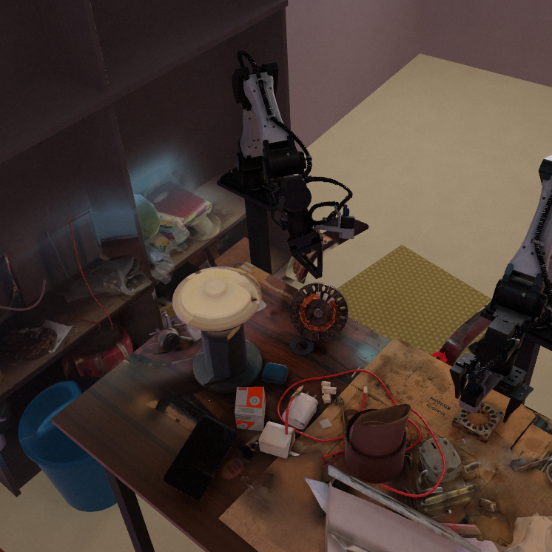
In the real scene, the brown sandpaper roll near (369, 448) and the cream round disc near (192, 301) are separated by 43 cm, point to point.
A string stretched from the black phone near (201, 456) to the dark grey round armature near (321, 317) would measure 41 cm.
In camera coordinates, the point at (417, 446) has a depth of 142 cm.
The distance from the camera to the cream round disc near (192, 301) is 144 cm.
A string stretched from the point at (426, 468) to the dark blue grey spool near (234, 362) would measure 43 cm.
